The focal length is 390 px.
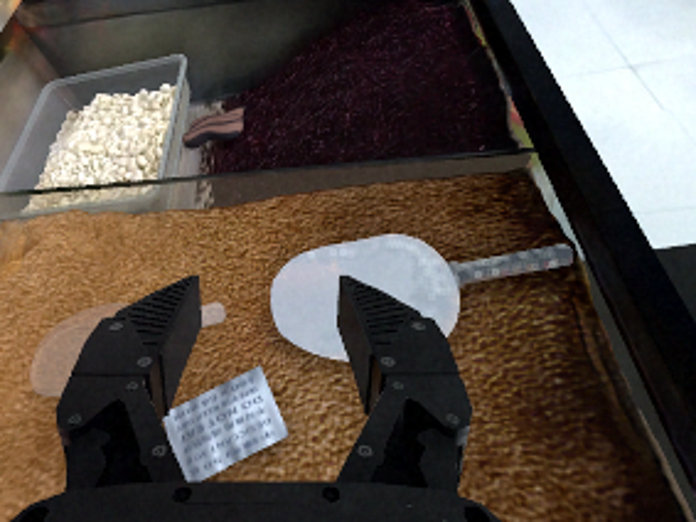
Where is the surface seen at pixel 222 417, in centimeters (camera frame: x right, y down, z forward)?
(-11.5, 13.6, 33.9)

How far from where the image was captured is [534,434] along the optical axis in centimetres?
36.4

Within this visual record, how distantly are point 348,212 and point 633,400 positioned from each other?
0.291 meters

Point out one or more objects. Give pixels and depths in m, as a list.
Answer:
- transparent divider [161, 200]: 0.458 m
- clear tub [75, 97]: 0.646 m
- wavy striped strip [232, 124]: 0.667 m

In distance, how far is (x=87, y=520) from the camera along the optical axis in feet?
0.183

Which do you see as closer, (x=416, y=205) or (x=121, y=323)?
(x=121, y=323)

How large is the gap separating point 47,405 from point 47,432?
0.100 ft

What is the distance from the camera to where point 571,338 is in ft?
1.284

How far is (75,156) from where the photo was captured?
0.571 meters

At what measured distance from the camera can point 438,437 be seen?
0.355 ft

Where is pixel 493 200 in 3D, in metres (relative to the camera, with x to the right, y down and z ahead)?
(0.149, -0.069, 0.465)

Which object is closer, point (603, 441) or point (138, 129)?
point (603, 441)

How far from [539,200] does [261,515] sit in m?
0.459

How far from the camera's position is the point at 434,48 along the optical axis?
0.589m

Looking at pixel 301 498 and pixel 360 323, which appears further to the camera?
pixel 360 323

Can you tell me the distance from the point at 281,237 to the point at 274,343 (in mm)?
131

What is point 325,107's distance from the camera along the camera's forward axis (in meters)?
0.606

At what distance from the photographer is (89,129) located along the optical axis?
602mm
